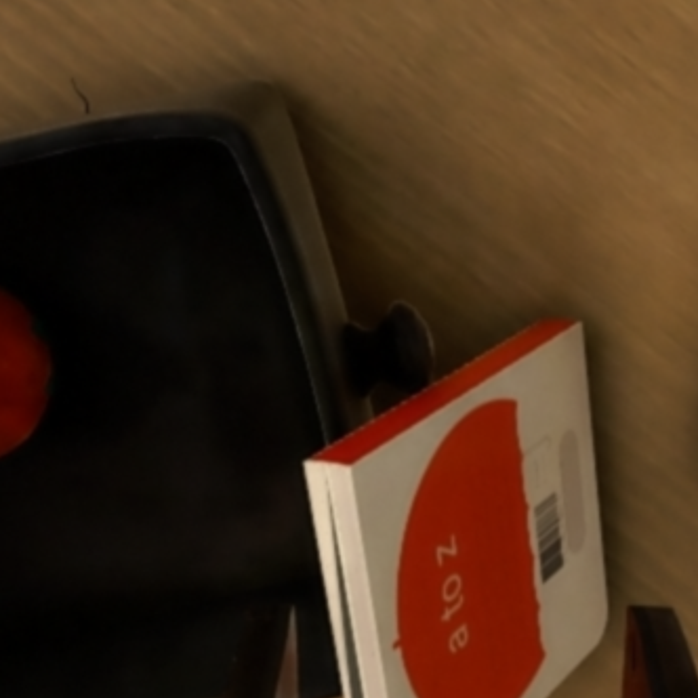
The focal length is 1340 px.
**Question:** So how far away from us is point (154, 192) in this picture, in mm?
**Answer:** roughly 330 millimeters

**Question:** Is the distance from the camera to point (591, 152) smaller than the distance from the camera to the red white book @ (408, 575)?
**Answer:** no

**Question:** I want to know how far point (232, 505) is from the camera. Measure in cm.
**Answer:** roughly 35.9 centimeters

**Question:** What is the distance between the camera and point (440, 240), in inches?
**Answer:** roughly 13.6 inches

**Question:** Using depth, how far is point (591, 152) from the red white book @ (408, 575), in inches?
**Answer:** roughly 4.8 inches

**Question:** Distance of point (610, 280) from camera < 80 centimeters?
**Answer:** yes

